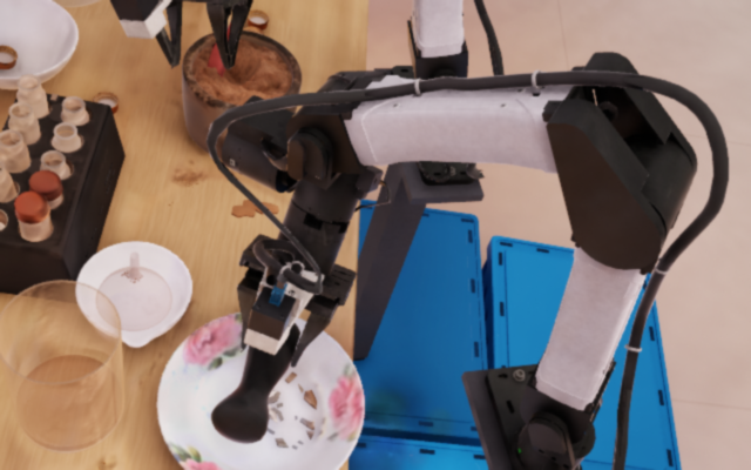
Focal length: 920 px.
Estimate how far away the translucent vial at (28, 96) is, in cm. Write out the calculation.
Actual size ≈ 2.9 cm
Opposite edges: (17, 99), (45, 92)
Size in pixels = sqrt((45 - 17)^2 + (99 - 92)^2) = 29 px
Distance = focal length * actual size / size in pixels = 920 * 2.9 / 29 = 92.0 cm
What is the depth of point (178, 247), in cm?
101.3
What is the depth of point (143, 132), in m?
1.102
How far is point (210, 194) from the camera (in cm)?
106.6
